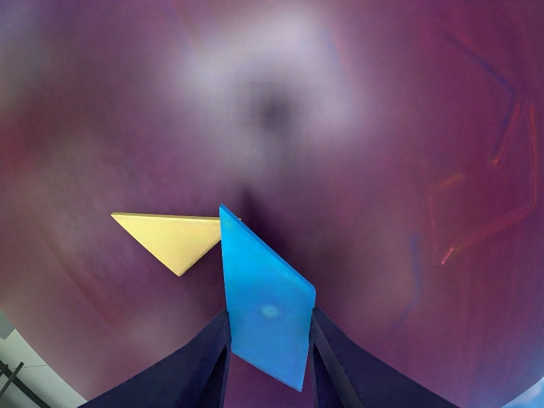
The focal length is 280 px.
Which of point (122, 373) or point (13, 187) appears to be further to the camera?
point (122, 373)

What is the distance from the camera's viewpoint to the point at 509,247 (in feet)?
0.454

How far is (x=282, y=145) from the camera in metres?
0.118

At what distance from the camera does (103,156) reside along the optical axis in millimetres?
119

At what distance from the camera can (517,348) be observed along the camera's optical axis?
184 millimetres

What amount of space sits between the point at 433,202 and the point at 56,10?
0.226m

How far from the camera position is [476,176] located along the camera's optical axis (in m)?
0.122

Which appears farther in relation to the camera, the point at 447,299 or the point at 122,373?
the point at 122,373

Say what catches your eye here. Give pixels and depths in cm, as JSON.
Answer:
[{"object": "yellow triangle", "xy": [187, 234], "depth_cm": 12.9}, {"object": "blue parallelogram", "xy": [253, 275], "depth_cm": 9.5}]

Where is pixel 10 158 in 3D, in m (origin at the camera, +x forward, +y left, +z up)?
(0.117, 0.163, 0.028)

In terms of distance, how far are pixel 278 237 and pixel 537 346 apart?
1.162 ft

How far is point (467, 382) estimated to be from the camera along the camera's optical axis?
197 mm

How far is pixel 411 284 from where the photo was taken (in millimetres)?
145

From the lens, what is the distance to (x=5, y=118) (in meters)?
0.108

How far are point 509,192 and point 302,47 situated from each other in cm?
14.5

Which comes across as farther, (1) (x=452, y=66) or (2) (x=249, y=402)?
(2) (x=249, y=402)

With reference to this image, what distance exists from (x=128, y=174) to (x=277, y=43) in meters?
0.091

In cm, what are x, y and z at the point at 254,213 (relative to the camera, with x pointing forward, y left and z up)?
(12.9, 0.8, -0.4)
